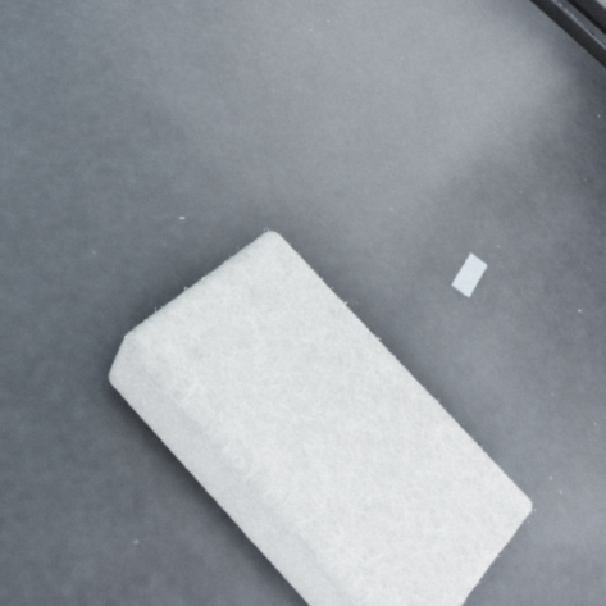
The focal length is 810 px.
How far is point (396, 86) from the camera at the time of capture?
32.6cm

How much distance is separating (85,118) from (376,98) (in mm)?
115

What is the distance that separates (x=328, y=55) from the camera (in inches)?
12.58

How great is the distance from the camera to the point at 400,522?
0.20 m

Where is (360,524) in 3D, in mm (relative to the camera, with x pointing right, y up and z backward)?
(14, -54, -199)

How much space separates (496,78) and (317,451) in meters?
0.21

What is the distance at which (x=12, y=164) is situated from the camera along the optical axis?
0.24 metres

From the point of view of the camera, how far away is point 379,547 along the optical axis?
198mm

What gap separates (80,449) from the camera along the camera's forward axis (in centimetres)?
21.2

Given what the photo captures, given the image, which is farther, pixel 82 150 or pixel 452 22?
pixel 452 22

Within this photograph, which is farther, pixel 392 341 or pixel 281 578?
pixel 392 341

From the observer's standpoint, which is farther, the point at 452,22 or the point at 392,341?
the point at 452,22

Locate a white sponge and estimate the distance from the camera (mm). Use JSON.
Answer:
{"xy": [378, 488], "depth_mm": 205}

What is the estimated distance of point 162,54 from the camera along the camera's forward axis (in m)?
0.29

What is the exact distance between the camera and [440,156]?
31.3cm

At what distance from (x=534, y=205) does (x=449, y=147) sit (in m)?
0.04

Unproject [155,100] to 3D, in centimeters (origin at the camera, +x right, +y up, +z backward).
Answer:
(-5.0, 6.8, -27.6)

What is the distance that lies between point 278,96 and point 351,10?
6.4cm
